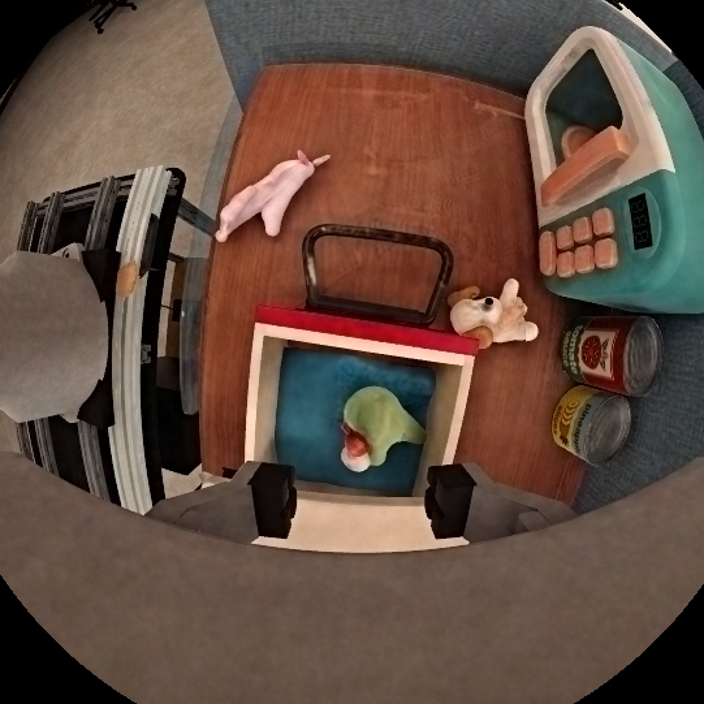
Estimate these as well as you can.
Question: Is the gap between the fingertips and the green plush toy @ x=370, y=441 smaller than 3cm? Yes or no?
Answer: No

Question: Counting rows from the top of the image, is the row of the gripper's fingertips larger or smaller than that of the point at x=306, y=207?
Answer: Larger

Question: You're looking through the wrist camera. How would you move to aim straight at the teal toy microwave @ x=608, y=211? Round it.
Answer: Right 15cm; up 12cm

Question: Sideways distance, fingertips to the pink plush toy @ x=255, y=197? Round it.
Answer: Left 8cm

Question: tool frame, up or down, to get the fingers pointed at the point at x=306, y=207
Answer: Up

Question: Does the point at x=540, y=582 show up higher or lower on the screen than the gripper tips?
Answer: Lower

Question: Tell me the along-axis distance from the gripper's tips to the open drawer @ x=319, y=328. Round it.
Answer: 6cm

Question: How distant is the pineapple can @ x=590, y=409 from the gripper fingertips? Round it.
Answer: 21cm

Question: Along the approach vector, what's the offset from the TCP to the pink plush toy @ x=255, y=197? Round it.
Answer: 12cm

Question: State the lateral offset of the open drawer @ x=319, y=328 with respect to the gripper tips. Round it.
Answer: Left 2cm

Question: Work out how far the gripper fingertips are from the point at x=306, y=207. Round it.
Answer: 21cm

